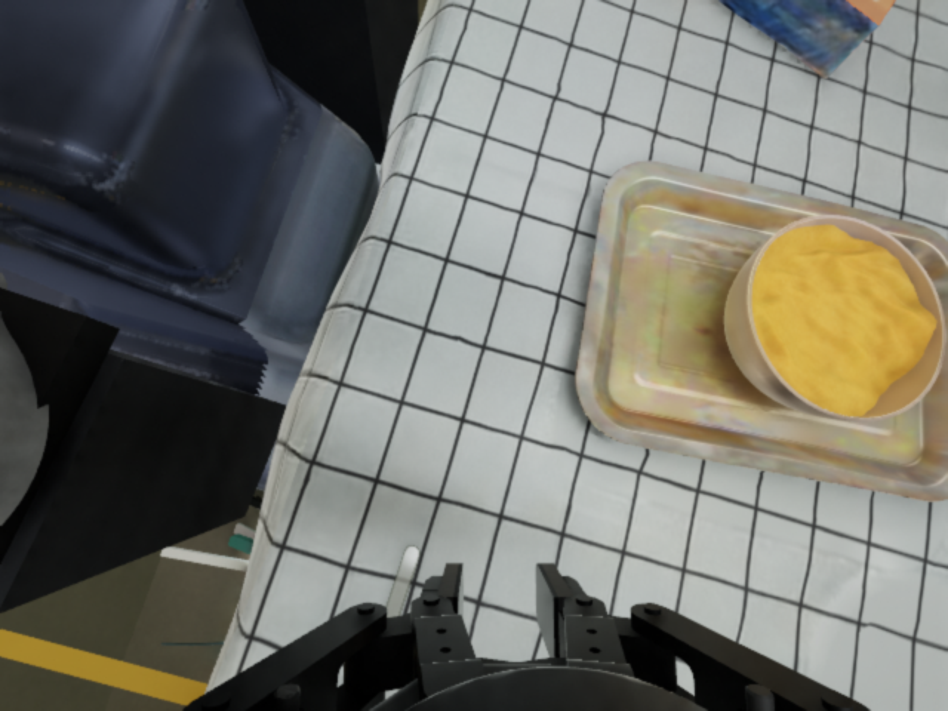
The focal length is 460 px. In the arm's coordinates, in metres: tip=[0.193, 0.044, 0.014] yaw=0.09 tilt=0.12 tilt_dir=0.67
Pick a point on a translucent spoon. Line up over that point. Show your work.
Translucent spoon: at (400, 588)
Going straight down, the gripper lands at: (474, 544)
Gap right in the image ≈ -0.042 m
Gap up in the image ≈ -0.021 m
Image right, in the arm's axes = (cos(yaw), sin(yaw)) = (cos(0.09), sin(0.09)) = (0.996, 0.090)
Image up, in the arm's axes = (-sin(yaw), cos(yaw)) = (-0.090, 0.996)
Move = gap right × image right + gap up × image up = -0.042 × (0.996, 0.090) + (-0.021) × (-0.090, 0.996) = (-0.040, -0.025) m
Target = tip + move = (0.193, 0.044) + (-0.040, -0.025) = (0.153, 0.019) m
Length of the move = √((-0.040)² + (-0.025)²) = 0.047 m
Lined up to begin with (within 0.02 m)? 0.047 ≥ 0.02, so no
